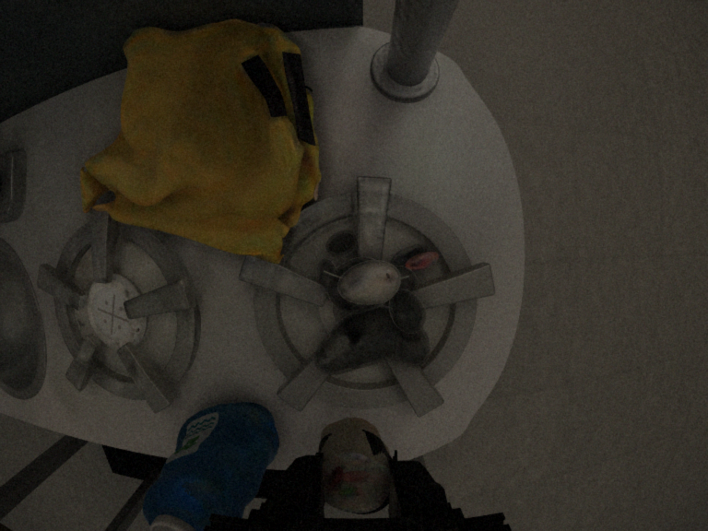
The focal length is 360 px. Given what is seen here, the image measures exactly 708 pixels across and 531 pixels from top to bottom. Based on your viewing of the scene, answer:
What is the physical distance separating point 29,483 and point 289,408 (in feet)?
1.915

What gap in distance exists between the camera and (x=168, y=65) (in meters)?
0.146

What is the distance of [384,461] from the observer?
0.403 feet

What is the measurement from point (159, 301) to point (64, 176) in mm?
138

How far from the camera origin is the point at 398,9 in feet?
0.383

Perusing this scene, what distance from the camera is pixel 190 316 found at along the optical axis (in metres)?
0.199

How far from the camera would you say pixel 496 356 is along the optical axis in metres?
0.211

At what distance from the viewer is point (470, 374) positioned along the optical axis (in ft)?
0.696

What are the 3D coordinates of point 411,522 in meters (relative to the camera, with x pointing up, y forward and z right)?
(-0.057, 0.064, 0.013)

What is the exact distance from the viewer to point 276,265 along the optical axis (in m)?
0.181

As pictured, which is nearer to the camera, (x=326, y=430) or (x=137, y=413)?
(x=326, y=430)

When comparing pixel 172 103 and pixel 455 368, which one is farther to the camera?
pixel 455 368

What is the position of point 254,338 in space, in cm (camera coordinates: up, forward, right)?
(-4.5, 21.0, -6.1)

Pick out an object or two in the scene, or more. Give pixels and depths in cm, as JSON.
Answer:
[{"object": "blue detergent bottle", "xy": [210, 455], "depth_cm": 14.8}, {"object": "yellow cloth", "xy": [226, 84], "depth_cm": 16.8}, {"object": "grey plush toy", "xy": [396, 282], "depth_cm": 16.8}]

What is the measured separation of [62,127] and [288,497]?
0.289m

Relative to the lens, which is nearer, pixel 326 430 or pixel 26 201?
pixel 326 430

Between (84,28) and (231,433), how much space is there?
0.804ft

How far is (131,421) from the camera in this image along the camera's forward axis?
22.0 cm
